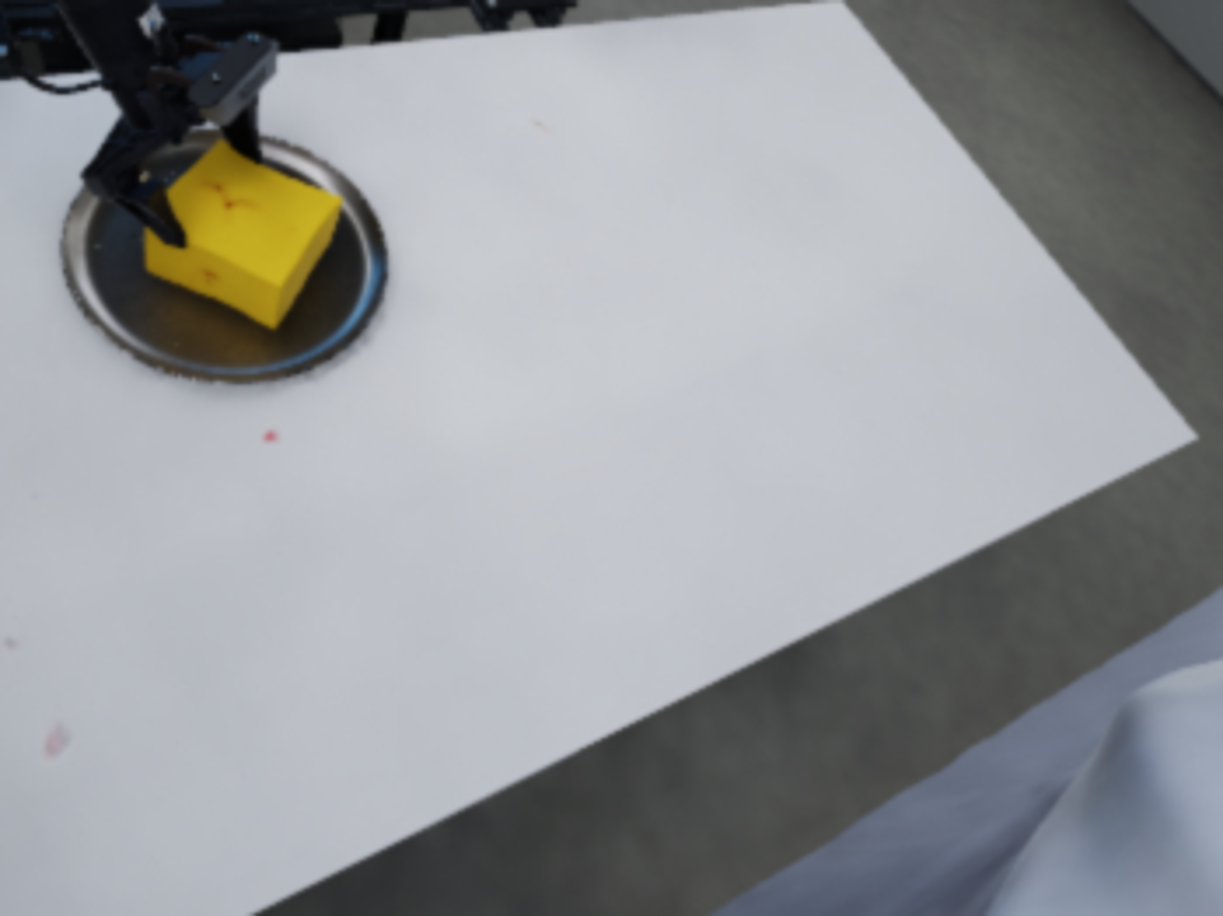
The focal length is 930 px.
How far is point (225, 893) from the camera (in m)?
0.561
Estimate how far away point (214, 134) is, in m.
0.847
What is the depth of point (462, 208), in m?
0.900
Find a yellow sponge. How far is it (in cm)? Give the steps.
Pixel: (277, 242)
Endpoints: (210, 296), (270, 168)
Span in pixels = √((270 − 210)² + (296 − 168)²) = 141 px
Physical span ≈ 11.5 cm
Distance = focal length × physical span / span in pixels = 930 × 11.5 / 141 = 75.9 cm
